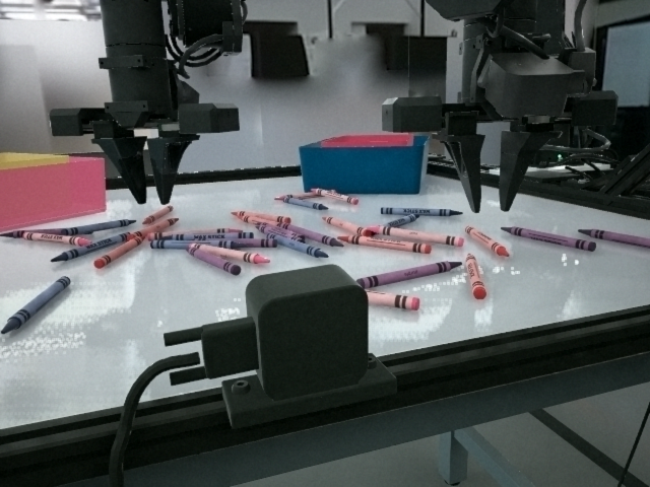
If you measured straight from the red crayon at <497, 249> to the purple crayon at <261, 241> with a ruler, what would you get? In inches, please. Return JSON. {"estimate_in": 8.1}
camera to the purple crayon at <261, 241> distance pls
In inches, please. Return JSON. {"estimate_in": 18.7}
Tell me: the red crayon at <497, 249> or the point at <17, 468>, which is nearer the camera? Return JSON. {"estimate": "point at <17, 468>"}
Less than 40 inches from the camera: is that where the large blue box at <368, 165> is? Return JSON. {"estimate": true}
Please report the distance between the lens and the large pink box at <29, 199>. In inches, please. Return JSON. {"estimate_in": 23.4}
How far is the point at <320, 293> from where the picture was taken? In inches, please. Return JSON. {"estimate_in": 8.1}
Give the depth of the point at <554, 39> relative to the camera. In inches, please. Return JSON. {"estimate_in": 24.7}
